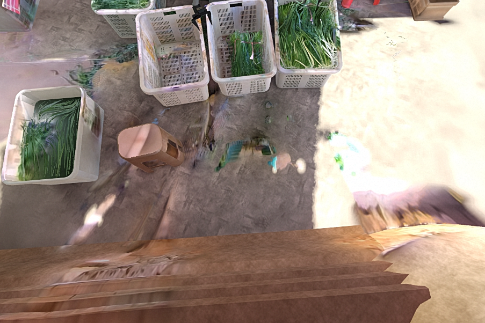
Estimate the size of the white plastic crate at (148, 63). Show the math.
Physical span: about 73.3 cm
Edges: (165, 8), (177, 104)
Apparent span = sqrt((177 - 165)^2 + (104 - 8)^2) = 97 px
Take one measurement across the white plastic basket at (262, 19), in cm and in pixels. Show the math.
Physical span: about 47.5 cm
Edges: (209, 50), (273, 43)
Apparent span = sqrt((273 - 209)^2 + (50 - 43)^2) = 64 px
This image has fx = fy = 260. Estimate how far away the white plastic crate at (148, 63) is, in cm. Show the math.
Distance from the camera = focal length * physical span / apparent span = 260 * 73.3 / 97 = 196.5 cm
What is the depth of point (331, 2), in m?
2.024
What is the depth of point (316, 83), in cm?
212.5
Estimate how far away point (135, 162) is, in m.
1.676
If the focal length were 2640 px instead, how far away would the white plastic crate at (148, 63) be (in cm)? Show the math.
Distance from the camera = focal length * physical span / apparent span = 2640 * 73.3 / 97 = 1995.0 cm
